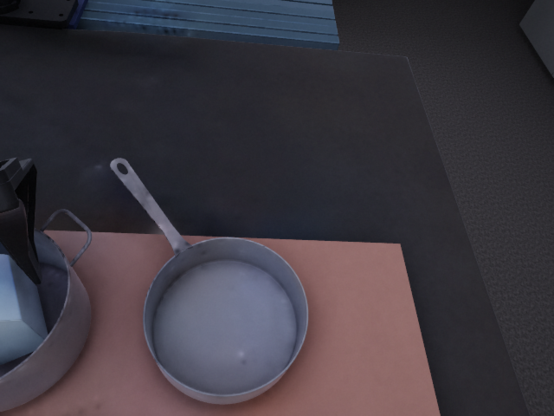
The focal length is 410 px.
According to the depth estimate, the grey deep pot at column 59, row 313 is 309 millimetres from the camera.
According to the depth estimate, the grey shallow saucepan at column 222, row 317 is 322 millimetres from the camera.
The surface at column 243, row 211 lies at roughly 439 millimetres from the camera.
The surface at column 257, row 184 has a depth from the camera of 462 millimetres.
